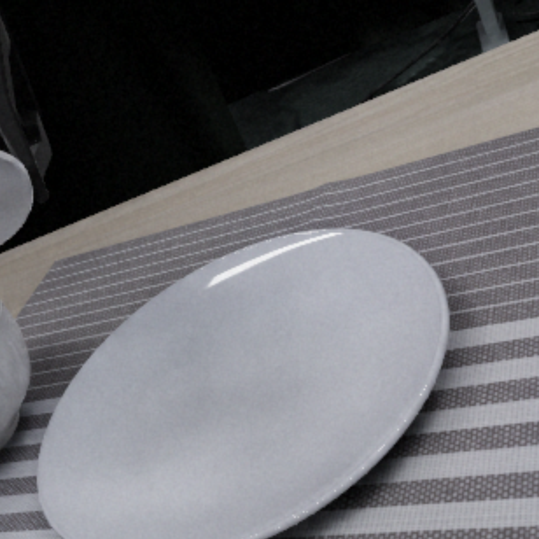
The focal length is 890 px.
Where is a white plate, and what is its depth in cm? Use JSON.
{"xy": [319, 354], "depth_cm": 39.1}
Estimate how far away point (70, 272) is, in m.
0.612
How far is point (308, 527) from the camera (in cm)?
32.9
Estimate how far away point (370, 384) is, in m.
0.361
